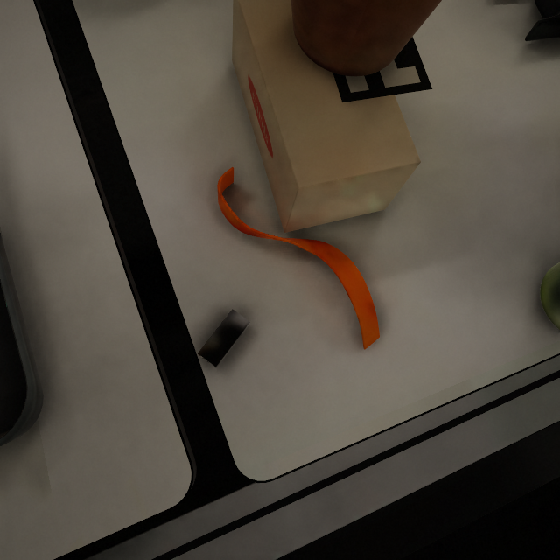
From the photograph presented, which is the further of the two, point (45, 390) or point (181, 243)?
point (181, 243)

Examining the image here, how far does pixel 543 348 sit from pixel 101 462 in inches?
10.53

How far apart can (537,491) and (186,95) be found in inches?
42.21

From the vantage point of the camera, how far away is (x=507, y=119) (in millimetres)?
352

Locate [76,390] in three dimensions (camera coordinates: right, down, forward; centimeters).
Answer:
(-10.9, 5.9, 26.1)

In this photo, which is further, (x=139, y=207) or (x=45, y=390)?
(x=139, y=207)

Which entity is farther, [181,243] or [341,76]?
[181,243]

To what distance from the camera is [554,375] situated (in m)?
0.463

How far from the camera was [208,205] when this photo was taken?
1.012 feet

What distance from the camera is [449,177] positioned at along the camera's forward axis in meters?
0.333

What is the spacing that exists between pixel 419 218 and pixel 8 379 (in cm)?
26.0

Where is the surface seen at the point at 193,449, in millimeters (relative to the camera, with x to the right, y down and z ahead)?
(-171, 335, 968)

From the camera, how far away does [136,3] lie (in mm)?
345

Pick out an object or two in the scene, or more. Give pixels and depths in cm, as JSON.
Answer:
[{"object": "wooden box", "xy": [345, 129], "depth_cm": 26.2}, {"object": "small rectangular block", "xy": [234, 322], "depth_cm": 28.0}]

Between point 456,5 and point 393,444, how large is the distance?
0.362 meters

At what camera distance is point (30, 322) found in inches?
10.56

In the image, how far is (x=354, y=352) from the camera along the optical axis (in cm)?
29.2

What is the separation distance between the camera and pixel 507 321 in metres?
0.308
